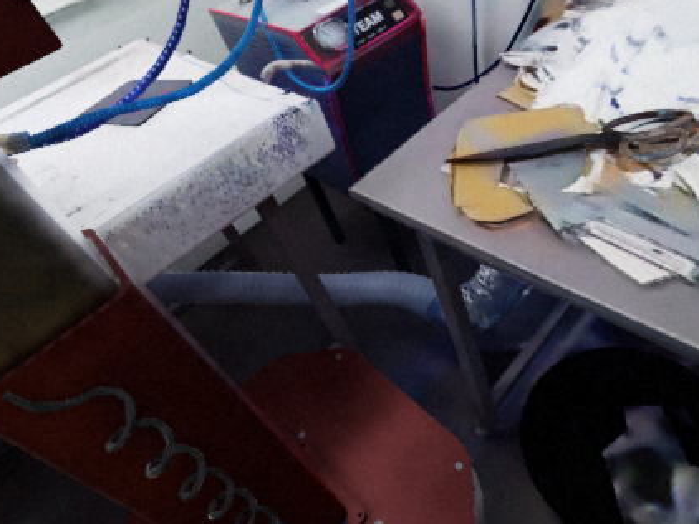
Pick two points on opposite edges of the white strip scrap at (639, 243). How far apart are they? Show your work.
True size: about 11.0 cm
Opposite edges: (589, 221), (694, 268)
Size in the image = sqrt((694 - 589)^2 + (268 - 221)^2) = 115 px
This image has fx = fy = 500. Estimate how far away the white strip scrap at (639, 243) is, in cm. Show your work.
Depth = focal length * true size / size in the image = 500 * 11.0 / 115 = 47.8 cm
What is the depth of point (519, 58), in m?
0.821
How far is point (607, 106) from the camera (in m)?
0.670
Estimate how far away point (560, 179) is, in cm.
60.0
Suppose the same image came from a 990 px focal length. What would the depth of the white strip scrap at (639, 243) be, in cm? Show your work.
Depth = focal length * true size / size in the image = 990 * 11.0 / 115 = 94.7 cm
